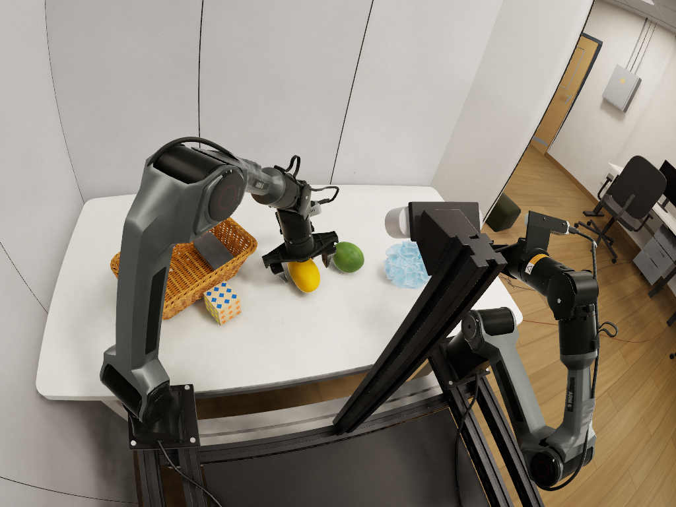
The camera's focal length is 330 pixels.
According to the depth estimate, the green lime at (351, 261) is 75.9 cm from the camera.
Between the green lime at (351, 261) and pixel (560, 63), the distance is 105.9 cm.
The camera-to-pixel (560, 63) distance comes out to 85.3 cm.
